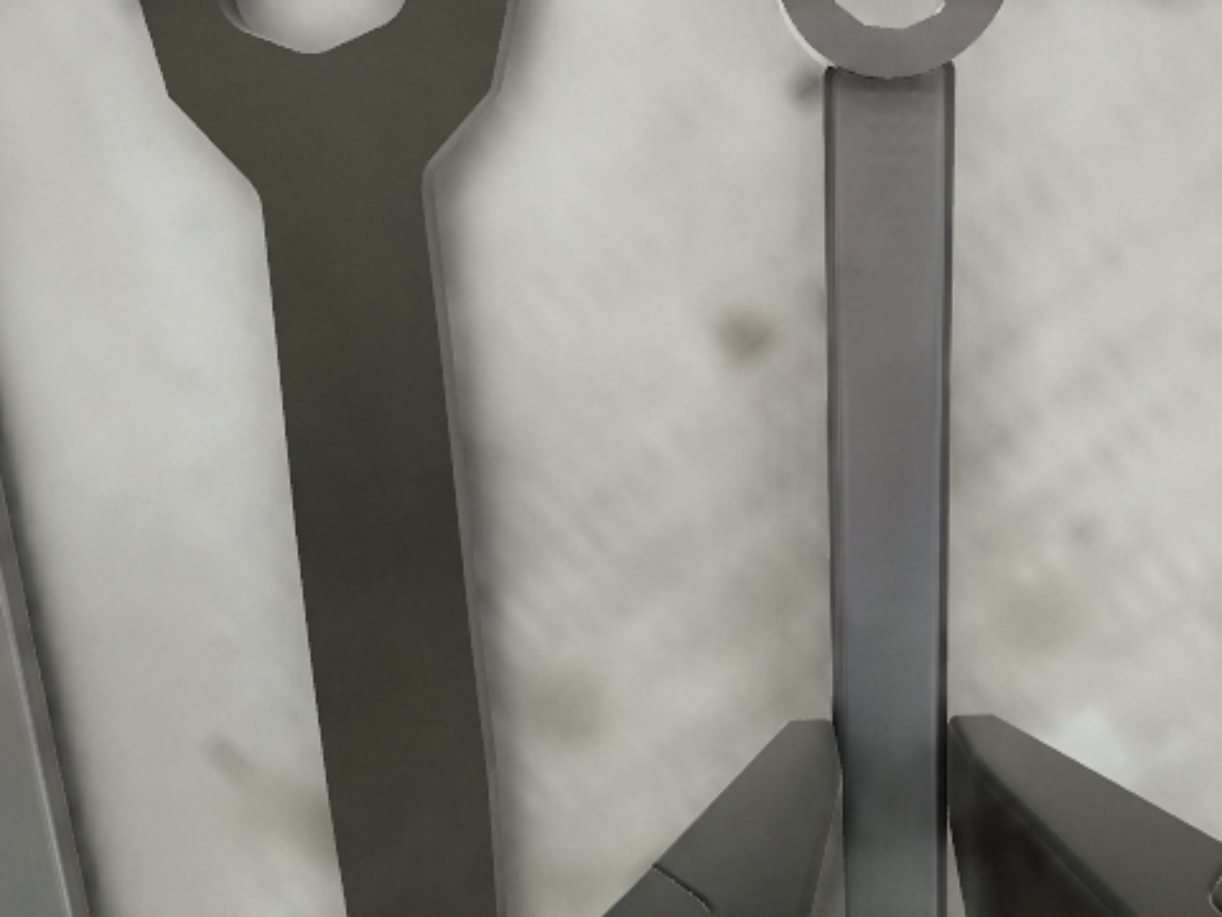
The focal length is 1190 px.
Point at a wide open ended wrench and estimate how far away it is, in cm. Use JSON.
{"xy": [388, 357], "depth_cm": 11.9}
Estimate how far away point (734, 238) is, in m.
0.121
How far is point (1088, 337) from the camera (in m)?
0.122
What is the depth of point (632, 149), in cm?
11.9
